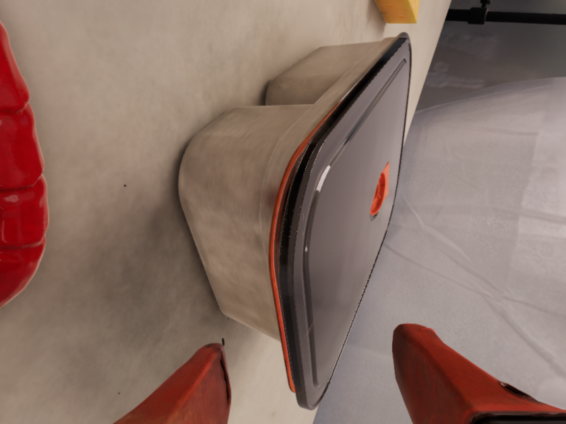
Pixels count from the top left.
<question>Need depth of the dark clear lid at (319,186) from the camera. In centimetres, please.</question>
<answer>Roughly 13.4 cm.</answer>
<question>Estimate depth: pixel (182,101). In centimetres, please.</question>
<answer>Roughly 18.0 cm.</answer>
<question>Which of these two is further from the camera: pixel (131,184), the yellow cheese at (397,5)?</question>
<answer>The yellow cheese at (397,5).</answer>
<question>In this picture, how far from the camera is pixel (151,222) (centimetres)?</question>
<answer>Roughly 17.5 cm.</answer>
